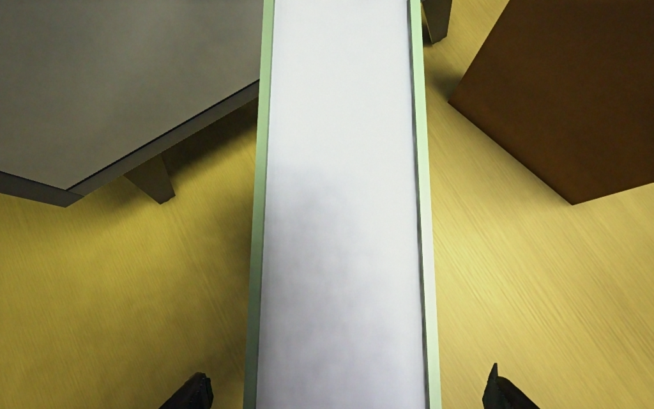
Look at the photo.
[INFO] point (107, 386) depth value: 32.7 cm
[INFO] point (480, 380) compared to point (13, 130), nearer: point (13, 130)
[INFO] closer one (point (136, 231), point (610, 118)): point (610, 118)
